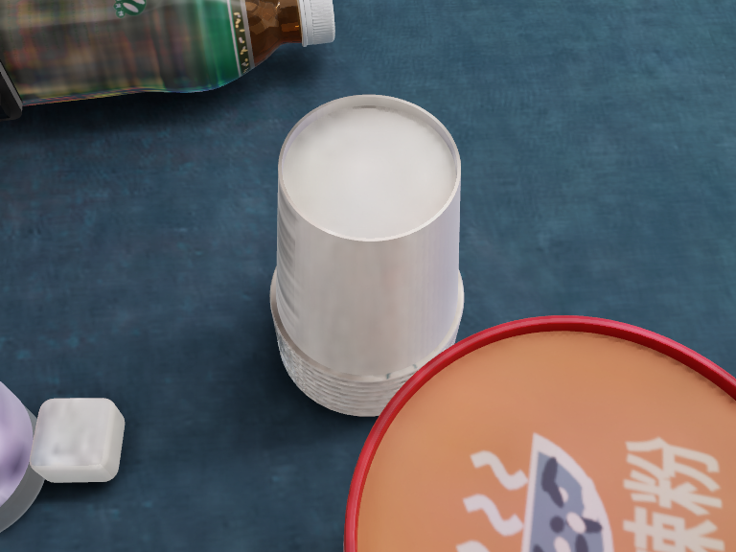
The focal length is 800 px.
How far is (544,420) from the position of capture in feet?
0.66

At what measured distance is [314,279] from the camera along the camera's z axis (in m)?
0.25

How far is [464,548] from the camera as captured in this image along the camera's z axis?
0.18 meters

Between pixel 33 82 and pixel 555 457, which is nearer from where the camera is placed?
pixel 555 457

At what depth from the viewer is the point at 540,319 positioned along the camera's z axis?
0.21m

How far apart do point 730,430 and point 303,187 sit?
0.13 m

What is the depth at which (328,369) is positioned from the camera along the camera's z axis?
28.8cm

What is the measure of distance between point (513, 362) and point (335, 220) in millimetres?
65

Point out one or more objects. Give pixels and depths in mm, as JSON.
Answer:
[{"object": "paper cup", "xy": [373, 254], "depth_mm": 227}, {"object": "small white block", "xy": [70, 424], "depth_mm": 291}]

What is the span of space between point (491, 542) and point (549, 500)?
0.70 inches

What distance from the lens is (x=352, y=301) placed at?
248mm

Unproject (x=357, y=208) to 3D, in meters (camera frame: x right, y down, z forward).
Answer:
(-0.003, -0.020, 0.233)

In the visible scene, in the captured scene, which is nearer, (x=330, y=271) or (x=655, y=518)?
(x=655, y=518)

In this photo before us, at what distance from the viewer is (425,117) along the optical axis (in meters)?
0.25

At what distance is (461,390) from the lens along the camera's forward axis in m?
0.20

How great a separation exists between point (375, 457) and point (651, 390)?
0.07 metres

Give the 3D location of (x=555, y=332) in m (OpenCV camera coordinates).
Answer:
(0.050, 0.015, 0.212)
